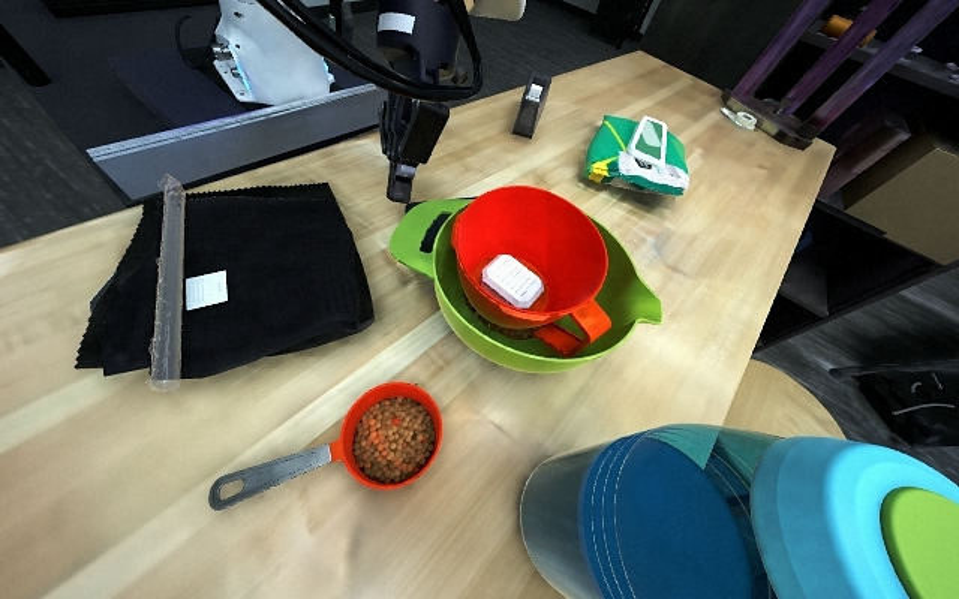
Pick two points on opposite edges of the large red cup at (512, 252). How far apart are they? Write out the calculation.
Physical size ≈ 13.5 cm
Edge pixels: (454, 224), (596, 293)
Apparent size = √((596 - 454)² + (293 - 224)²) = 158 px
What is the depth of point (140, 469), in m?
0.215
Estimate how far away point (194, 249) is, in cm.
27.9
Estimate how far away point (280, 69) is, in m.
0.504
